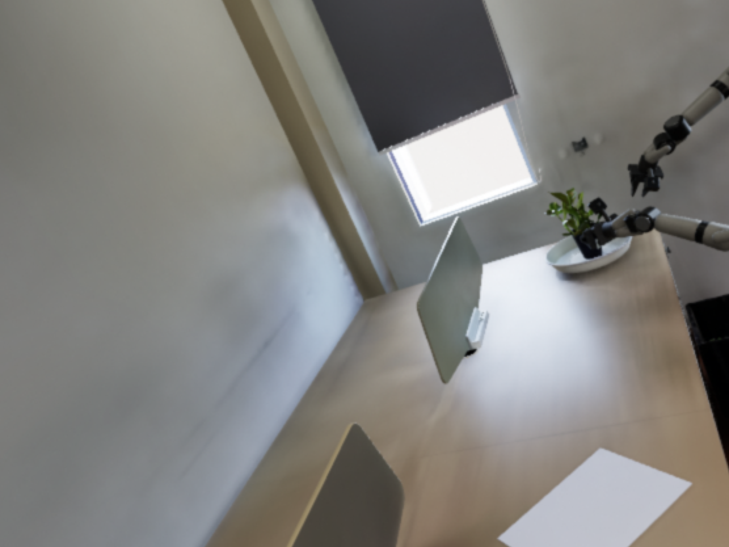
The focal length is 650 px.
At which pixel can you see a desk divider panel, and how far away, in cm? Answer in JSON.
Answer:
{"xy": [451, 335], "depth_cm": 188.1}

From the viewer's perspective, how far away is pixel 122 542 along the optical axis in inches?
57.59

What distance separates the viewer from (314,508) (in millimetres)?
1061

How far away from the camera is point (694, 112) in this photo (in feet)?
6.633

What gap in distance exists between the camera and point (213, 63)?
2366 mm

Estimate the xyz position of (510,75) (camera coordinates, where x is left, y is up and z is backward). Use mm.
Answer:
(-549, 743, -2473)

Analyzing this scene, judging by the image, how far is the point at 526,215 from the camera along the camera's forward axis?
8.850ft

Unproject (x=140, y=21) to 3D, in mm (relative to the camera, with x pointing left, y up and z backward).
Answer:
(703, 791, -2064)

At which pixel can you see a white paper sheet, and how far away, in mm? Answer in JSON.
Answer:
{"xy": [607, 495], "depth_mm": 1216}

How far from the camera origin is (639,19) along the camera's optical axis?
2.305m

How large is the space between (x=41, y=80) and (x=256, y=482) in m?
1.196

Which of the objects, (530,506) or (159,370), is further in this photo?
(159,370)

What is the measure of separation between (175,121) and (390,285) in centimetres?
124.0

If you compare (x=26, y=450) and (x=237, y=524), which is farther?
(x=237, y=524)

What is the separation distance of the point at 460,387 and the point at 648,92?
136.0cm

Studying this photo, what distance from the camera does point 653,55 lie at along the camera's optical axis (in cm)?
233.6

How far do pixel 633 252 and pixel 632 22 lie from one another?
831 millimetres

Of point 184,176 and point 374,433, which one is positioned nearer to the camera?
point 374,433

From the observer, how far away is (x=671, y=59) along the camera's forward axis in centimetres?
232.3
